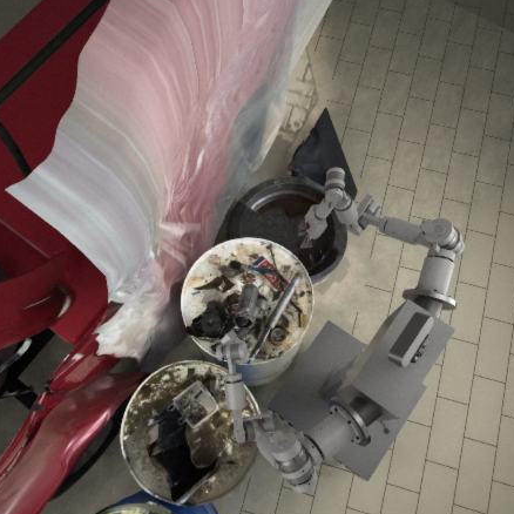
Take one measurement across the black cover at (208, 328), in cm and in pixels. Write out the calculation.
Actual size ≈ 17.9 cm
Opposite edges: (200, 340), (225, 307)
Size in the image = √((225 − 200)² + (340 − 307)²) = 41 px
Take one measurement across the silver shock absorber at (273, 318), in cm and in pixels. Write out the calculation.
Actual size ≈ 48.5 cm
Opposite edges: (247, 363), (302, 270)
Size in the image = √((302 − 247)² + (363 − 270)²) = 108 px
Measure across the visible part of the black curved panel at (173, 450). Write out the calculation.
Actual size ≈ 31.0 cm
Opposite edges: (150, 420), (198, 481)
Size in the image = √((198 − 150)² + (481 − 420)²) = 78 px
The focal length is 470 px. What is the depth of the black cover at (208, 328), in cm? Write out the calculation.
Distance from the camera = focal length × actual size / size in the image = 470 × 17.9 / 41 = 205.2 cm
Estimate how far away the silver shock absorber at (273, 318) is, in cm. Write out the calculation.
Distance from the camera = focal length × actual size / size in the image = 470 × 48.5 / 108 = 211.1 cm
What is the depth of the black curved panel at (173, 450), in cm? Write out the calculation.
Distance from the camera = focal length × actual size / size in the image = 470 × 31.0 / 78 = 186.8 cm
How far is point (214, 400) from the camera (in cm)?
193.7
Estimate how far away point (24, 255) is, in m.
2.037
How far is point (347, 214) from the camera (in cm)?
167.8
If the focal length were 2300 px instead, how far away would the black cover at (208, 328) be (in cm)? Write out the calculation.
Distance from the camera = focal length × actual size / size in the image = 2300 × 17.9 / 41 = 1004.1 cm
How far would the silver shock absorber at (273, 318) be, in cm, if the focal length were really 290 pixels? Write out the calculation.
Distance from the camera = focal length × actual size / size in the image = 290 × 48.5 / 108 = 130.2 cm
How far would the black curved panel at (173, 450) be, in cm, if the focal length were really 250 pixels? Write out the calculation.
Distance from the camera = focal length × actual size / size in the image = 250 × 31.0 / 78 = 99.4 cm
